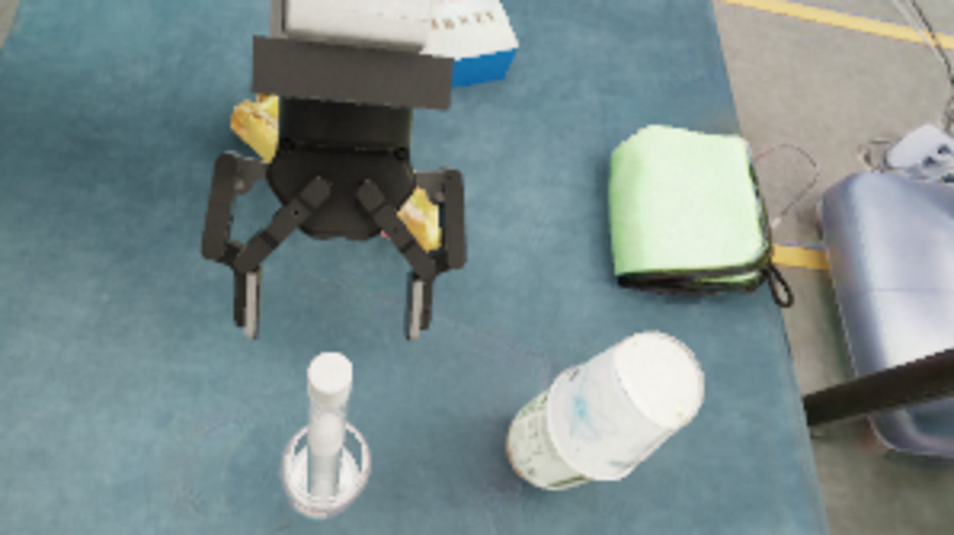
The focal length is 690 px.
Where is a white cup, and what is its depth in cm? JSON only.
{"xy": [645, 411], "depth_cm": 36.7}
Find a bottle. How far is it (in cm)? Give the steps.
Position in the image: (526, 443)
Endpoints: (520, 410), (561, 489)
Size in the image = sqrt((561 - 520)^2 + (489 - 410)^2) = 89 px
Actual size ≈ 5.9 cm
Depth = focal length * actual size / size in the image = 690 * 5.9 / 89 = 45.7 cm
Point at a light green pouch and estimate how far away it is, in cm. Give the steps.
Position in the image: (673, 232)
Endpoints: (695, 294), (712, 134)
Size in the image = sqrt((712 - 695)^2 + (294 - 134)^2) = 161 px
Actual size ≈ 15.9 cm
Depth = focal length * actual size / size in the image = 690 * 15.9 / 161 = 68.1 cm
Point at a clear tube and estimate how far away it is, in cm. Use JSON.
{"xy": [318, 443], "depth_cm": 37.4}
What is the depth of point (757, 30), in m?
1.994
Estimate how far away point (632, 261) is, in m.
0.626
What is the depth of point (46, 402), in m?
0.486
